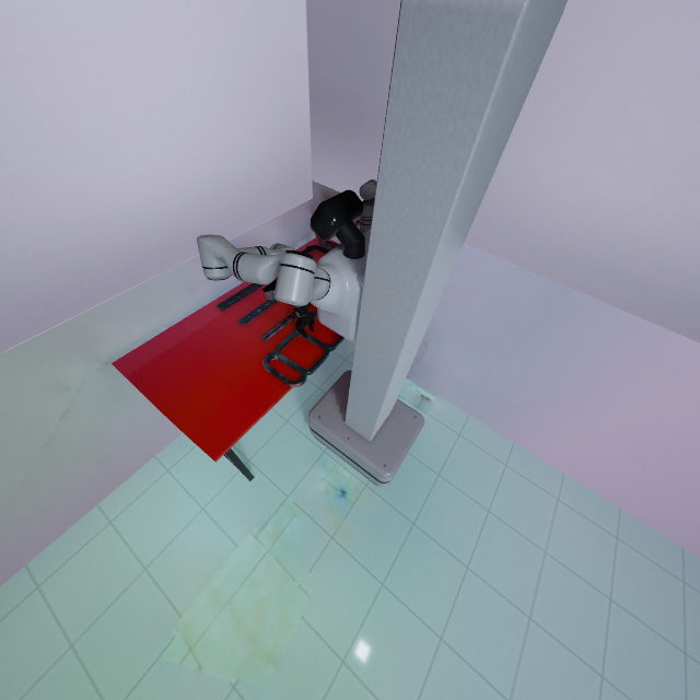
Q1. Of the spot at pixel x=465, y=89 and the spot at pixel x=408, y=410, which is a longer way from the camera?
A1. the spot at pixel x=408, y=410

Q2. Next: the spot at pixel x=214, y=241 or the spot at pixel x=392, y=450, which is closer to the camera?
A2. the spot at pixel x=214, y=241

Q3. Estimate depth: the spot at pixel x=447, y=66.
A3. 36.2 centimetres

